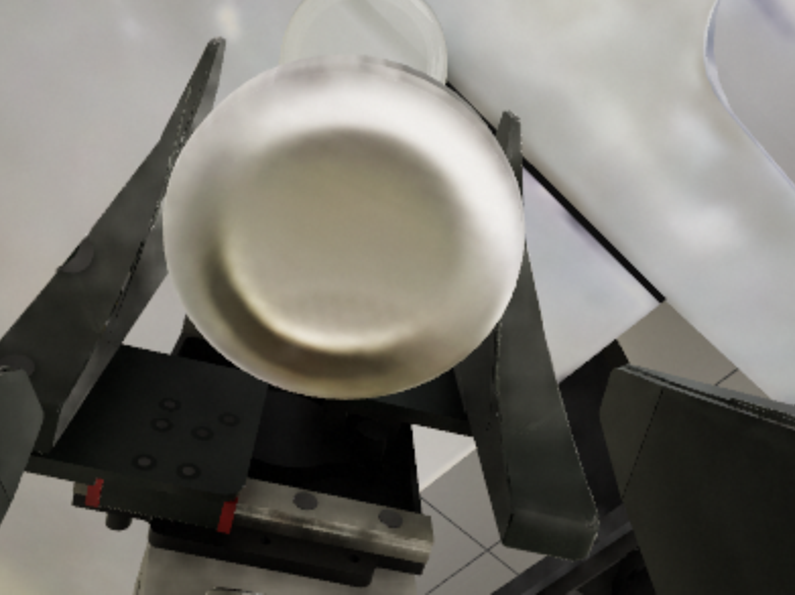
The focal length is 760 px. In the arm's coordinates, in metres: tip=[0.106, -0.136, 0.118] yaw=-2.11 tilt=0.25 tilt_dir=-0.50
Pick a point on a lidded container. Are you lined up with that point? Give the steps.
Lidded container: at (397, 222)
Going straight down, the gripper lands at: (327, 276)
Error right in the image ≈ 0.012 m
Error up in the image ≈ 0.011 m
Image right, in the arm's axes = (cos(yaw), sin(yaw)) = (cos(-2.11), sin(-2.11)) = (-0.513, -0.858)
Image up, in the arm's axes = (-sin(yaw), cos(yaw)) = (0.858, -0.513)
Move = error right · image right + error up · image up = 0.012 · (-0.513, -0.858) + 0.011 · (0.858, -0.513) = (0.003, -0.016) m
Goal = tip + move = (0.106, -0.136) + (0.003, -0.016) = (0.109, -0.152) m
Distance to move = √(0.003² + (-0.016)²) = 0.016 m
Lined up (within 0.02 m)? 0.016 < 0.02, so yes
